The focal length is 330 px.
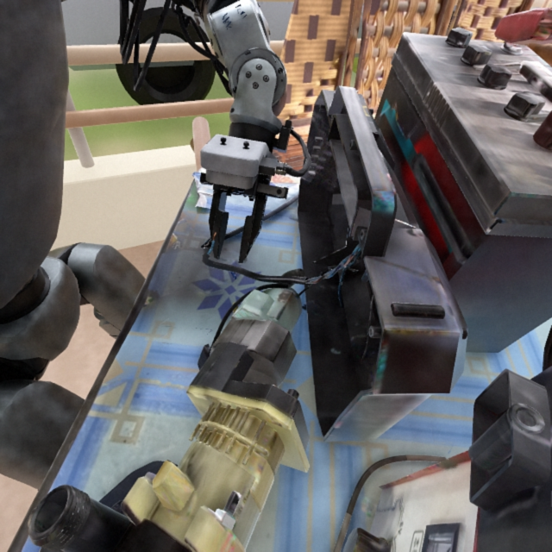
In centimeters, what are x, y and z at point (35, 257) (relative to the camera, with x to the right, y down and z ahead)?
(-23.4, -1.8, 32.6)

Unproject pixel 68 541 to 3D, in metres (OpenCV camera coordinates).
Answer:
(-0.100, 0.128, 0.161)

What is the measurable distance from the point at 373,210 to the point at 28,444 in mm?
410

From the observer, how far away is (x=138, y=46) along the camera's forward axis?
0.394 meters

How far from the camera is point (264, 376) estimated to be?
27.5 centimetres

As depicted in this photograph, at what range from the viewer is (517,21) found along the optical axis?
11.34 inches

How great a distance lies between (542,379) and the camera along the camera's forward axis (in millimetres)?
135

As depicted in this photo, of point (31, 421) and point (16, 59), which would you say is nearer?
point (16, 59)

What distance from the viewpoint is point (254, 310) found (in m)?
0.276

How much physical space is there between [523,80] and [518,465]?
0.324 metres

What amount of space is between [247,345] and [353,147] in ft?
0.541

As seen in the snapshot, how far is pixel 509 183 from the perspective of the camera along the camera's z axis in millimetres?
194

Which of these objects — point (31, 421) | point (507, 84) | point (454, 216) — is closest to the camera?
point (454, 216)

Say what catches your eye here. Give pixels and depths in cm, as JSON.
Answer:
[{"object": "black cable", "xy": [275, 279], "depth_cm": 31.1}, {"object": "thin cable", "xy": [429, 457], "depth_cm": 29.3}, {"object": "red clamp", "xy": [524, 23], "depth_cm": 27.2}]

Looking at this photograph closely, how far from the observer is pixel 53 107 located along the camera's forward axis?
0.807 feet

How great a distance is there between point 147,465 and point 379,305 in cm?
22.4

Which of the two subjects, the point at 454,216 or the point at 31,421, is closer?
the point at 454,216

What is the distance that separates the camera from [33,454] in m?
0.351
